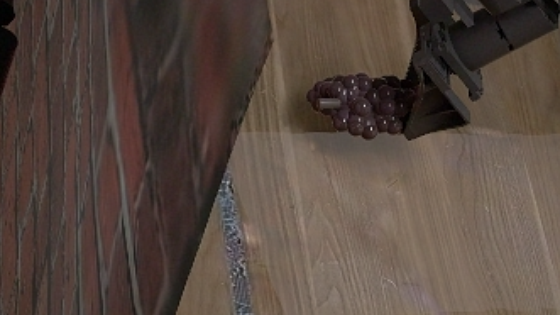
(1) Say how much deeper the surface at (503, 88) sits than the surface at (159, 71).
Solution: 1.40 m
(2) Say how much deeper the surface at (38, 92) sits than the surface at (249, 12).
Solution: 0.81 m
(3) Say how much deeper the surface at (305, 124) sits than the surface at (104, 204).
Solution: 1.12 m
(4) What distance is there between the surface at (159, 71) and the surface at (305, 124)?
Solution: 1.24 m
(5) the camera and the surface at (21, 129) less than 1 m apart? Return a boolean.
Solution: false
